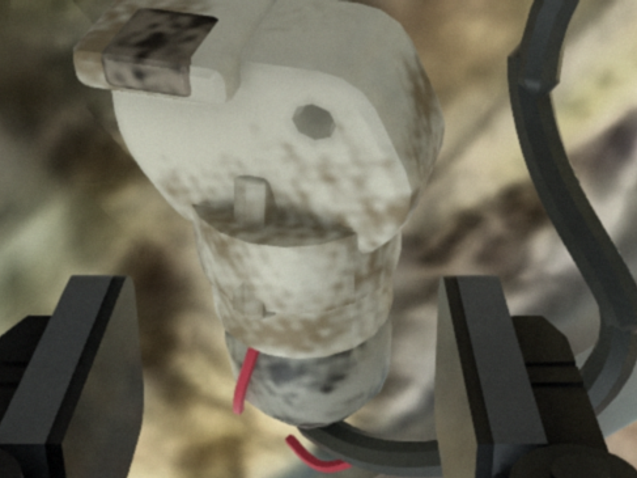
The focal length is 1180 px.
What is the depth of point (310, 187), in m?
0.16
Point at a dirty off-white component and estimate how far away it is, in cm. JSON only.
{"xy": [340, 109], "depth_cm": 15.1}
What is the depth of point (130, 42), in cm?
15.2
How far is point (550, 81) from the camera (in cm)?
15.9
